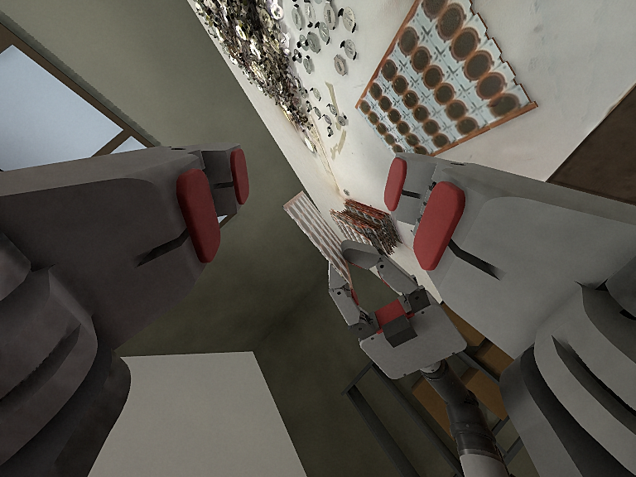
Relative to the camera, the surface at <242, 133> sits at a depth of 1408 millimeters.
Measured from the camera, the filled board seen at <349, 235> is 532 millimeters away.
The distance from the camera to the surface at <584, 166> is 703 millimeters.
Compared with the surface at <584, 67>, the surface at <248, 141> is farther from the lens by 1350 millimeters.
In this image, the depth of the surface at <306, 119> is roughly 385 millimeters.
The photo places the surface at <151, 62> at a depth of 977 millimeters.
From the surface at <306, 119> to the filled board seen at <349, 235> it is 302 millimeters.
